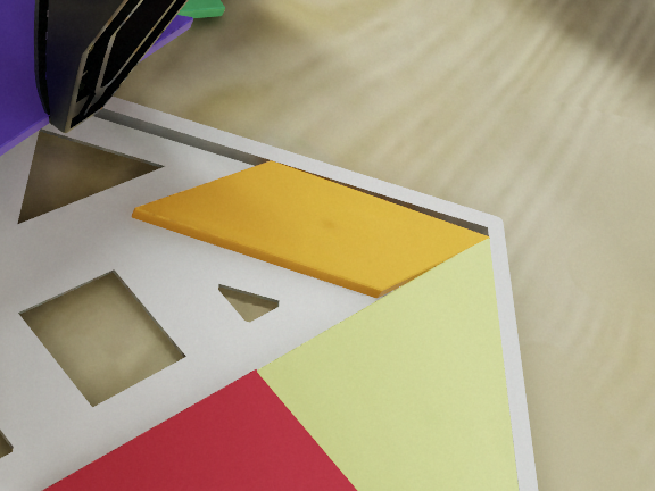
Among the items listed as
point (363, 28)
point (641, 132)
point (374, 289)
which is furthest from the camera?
point (641, 132)

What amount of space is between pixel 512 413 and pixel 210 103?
0.338ft

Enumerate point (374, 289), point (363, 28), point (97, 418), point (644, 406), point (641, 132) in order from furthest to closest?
point (641, 132)
point (363, 28)
point (644, 406)
point (374, 289)
point (97, 418)

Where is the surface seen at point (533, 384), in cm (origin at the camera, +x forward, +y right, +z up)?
(27.6, 4.7, -3.2)

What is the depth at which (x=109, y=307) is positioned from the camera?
0.241 meters

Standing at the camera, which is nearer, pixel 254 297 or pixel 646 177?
pixel 254 297

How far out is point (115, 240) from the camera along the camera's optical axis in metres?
0.248

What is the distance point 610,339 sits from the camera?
29.7 centimetres

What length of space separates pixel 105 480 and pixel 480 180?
0.145 m

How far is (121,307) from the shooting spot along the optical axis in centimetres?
24.2

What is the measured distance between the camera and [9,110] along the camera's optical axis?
0.226m

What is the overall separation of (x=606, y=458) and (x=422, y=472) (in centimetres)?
5.4

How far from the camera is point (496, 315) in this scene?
27.6cm

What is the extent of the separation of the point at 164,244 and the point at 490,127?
0.117 meters

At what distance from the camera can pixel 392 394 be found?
0.814 feet

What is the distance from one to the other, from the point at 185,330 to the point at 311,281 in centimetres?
3.5

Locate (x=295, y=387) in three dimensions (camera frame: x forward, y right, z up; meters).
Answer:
(0.239, -0.006, -0.028)

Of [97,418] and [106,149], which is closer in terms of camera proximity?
[97,418]

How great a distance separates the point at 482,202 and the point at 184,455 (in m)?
0.123

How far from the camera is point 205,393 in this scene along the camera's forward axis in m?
0.233

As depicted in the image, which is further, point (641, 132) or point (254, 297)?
point (641, 132)

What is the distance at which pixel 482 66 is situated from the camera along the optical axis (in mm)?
350

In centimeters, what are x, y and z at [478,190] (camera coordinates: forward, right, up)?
(31.3, 3.9, 1.4)
